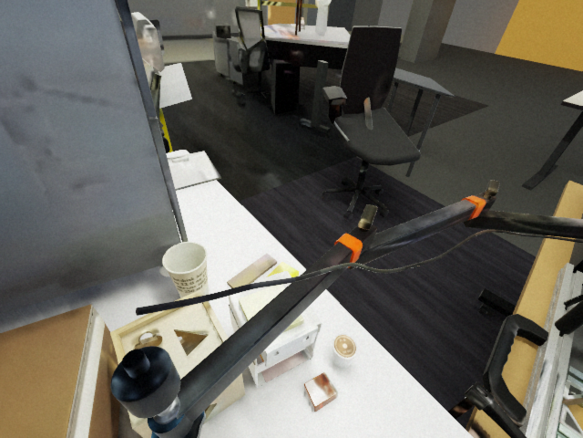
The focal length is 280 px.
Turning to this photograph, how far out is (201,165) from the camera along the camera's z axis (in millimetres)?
1030

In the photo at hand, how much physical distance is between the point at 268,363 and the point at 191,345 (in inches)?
7.52

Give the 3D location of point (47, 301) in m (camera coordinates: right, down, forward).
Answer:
(-0.513, 0.174, 0.597)

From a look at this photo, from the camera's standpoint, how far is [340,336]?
0.530 metres

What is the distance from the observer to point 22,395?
342 mm

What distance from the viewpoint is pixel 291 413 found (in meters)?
0.471

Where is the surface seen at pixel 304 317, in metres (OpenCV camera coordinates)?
(0.021, 0.156, 0.451)

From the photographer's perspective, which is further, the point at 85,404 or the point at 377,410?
the point at 377,410

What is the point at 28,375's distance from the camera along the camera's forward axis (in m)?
0.359

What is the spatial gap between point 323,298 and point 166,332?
1.114ft

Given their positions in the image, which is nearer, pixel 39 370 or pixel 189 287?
pixel 39 370

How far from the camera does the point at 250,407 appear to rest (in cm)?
47.4

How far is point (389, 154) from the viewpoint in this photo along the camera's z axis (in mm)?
1662

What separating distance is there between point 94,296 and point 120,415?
0.266 meters

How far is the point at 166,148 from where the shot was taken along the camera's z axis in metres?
1.439

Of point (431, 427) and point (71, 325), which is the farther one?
point (431, 427)

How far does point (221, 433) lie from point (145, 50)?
142.4 cm
